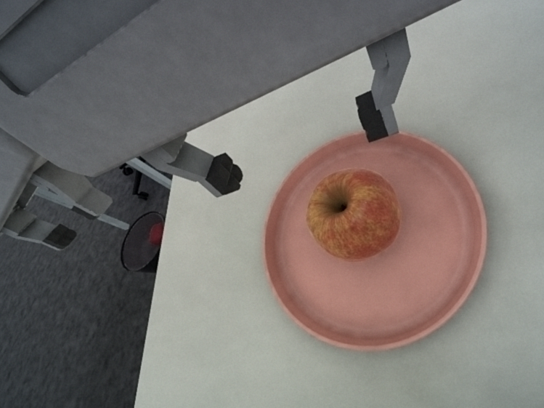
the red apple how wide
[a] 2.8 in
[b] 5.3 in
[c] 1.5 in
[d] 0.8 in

a

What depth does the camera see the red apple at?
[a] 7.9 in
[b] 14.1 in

a

